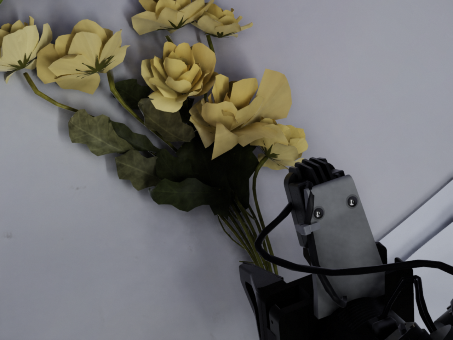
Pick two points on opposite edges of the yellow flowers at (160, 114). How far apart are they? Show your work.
True size ≈ 16.1 cm
Edge pixels: (118, 176), (233, 9)
Size in the image = sqrt((233 - 118)^2 + (176 - 9)^2) = 203 px
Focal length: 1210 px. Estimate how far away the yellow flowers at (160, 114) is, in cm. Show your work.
Distance from the camera = focal length * true size / size in the image = 1210 * 16.1 / 203 = 96.0 cm
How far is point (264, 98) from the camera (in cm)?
89.1
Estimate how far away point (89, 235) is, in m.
0.90
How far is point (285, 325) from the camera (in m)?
0.77
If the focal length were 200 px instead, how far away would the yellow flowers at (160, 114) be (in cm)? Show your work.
Distance from the camera = focal length * true size / size in the image = 200 * 16.1 / 203 = 15.9 cm
